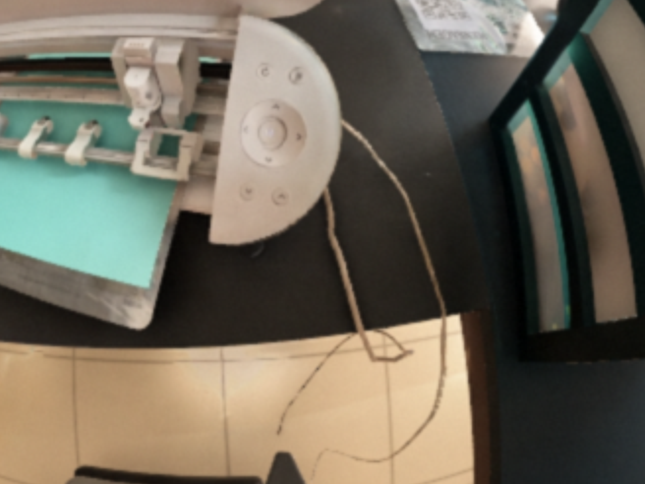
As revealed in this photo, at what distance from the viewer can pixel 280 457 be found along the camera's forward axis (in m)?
0.104

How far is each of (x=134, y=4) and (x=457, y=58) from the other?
332 millimetres

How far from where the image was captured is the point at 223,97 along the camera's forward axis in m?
0.251

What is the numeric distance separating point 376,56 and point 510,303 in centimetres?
27.0

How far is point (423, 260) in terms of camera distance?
0.939 feet

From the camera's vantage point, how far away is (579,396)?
0.884 ft

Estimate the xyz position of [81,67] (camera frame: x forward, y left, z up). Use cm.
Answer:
(23.5, 19.7, 14.2)

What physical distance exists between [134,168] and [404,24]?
335 mm

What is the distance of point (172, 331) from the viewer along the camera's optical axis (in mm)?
244

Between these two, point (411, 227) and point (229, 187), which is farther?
point (411, 227)

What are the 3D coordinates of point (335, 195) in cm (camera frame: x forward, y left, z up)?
(29.2, -1.0, 3.6)

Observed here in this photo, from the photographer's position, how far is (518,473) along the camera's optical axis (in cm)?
24.8

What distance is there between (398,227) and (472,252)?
0.229 feet

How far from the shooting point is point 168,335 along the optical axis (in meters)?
0.242

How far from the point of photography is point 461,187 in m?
0.311

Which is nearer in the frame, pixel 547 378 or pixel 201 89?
pixel 201 89

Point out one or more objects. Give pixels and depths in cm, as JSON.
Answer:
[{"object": "clear sleeve", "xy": [488, 30], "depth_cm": 37.7}, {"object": "cutting mat", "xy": [18, 201], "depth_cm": 21.5}]

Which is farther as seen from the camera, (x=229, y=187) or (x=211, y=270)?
(x=211, y=270)
